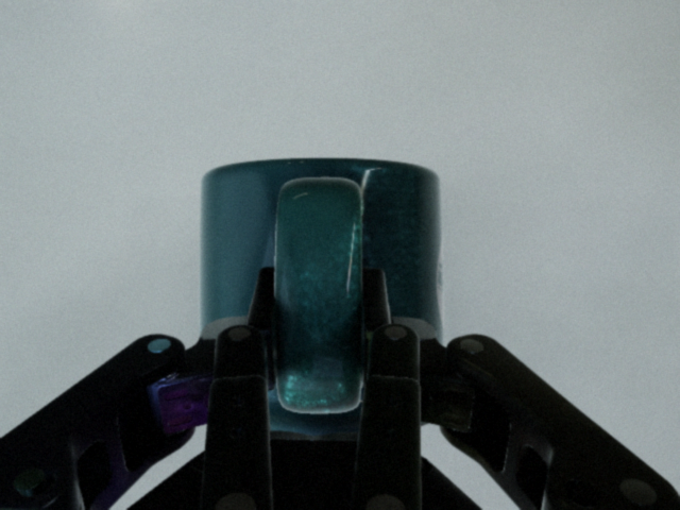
Operator: What depth would a depth sensor at the camera report for pixel (308, 350) (centimeters)? Number only.
Robot: 17.6
Operator: Let me know the depth of pixel (345, 214). Measure in centimeters. Number only.
Robot: 17.8
Operator: Pixel (43, 356) and pixel (417, 495): which of them is farther from the lens?
Robot: pixel (43, 356)
